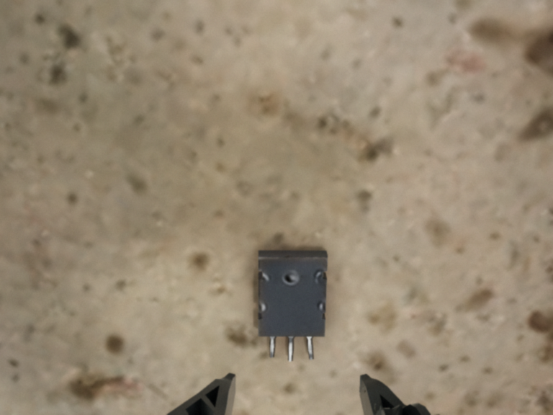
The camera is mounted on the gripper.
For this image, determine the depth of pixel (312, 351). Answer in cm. 21.7cm
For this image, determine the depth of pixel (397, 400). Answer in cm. 15.5cm
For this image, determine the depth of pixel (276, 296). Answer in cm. 20.8cm
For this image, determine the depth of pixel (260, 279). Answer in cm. 20.6cm
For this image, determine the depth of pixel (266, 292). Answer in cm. 20.8cm
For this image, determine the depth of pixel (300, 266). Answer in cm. 20.5cm
